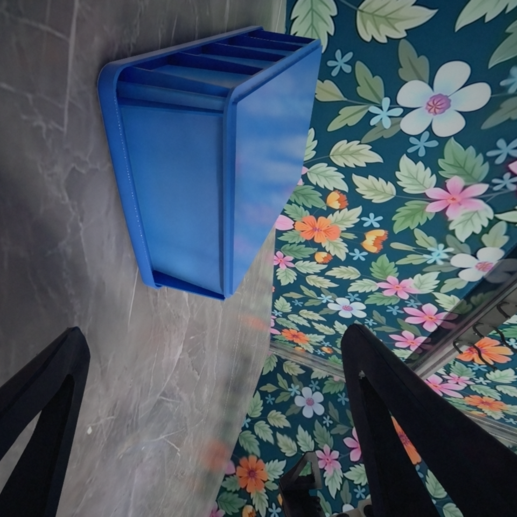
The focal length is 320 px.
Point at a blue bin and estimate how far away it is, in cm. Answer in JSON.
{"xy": [217, 106], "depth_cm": 12.7}
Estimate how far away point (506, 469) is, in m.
0.060
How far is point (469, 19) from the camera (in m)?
0.306
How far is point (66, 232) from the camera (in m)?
0.141
